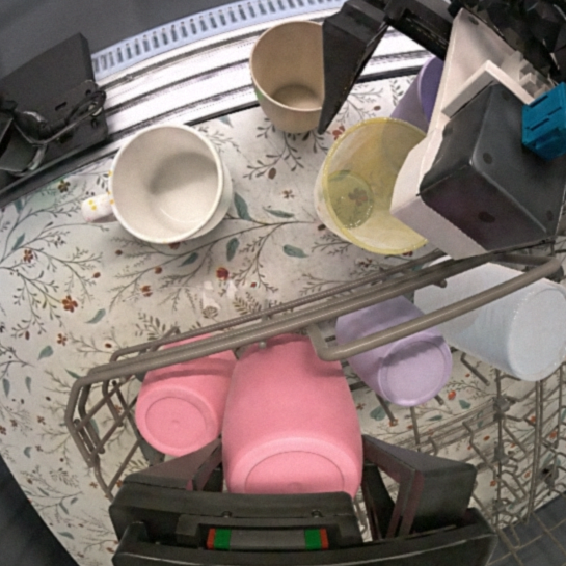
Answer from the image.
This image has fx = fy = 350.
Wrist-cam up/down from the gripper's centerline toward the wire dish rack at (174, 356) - up
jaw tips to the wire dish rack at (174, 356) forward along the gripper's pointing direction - 3 centimetres
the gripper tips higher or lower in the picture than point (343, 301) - lower
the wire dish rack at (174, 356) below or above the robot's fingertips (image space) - above
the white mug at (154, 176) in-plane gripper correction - left by 12 centimetres; up by 17 centimetres
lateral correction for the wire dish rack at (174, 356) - left
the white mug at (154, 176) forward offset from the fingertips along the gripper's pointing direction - 17 centimetres
